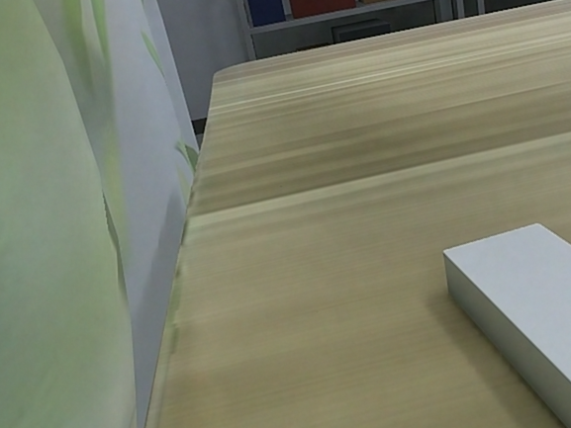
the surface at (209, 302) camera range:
0.14 metres.
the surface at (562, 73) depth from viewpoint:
0.26 metres.
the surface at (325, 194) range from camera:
0.19 metres.
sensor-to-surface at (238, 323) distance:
0.13 metres.
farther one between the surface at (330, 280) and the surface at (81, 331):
The surface at (330, 280).
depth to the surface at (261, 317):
0.13 metres.
